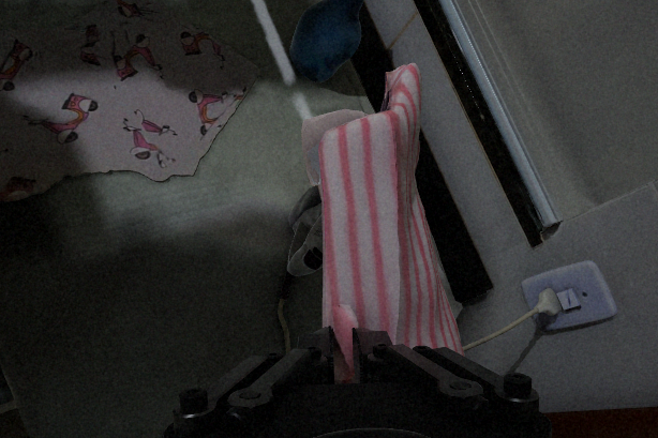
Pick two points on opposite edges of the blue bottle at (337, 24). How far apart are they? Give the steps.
True span ≈ 9.2 cm
Endpoints: (303, 13), (361, 33)
Span in pixels = √((361 - 303)² + (33 - 13)²) = 61 px
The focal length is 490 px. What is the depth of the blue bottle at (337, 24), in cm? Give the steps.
Depth = focal length · true span / span in pixels = 490 · 9.2 / 61 = 73.9 cm
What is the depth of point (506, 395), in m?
0.116
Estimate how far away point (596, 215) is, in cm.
59.8
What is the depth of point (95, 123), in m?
0.632
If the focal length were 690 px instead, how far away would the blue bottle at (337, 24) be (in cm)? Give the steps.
Depth = focal length · true span / span in pixels = 690 · 9.2 / 61 = 104.1 cm
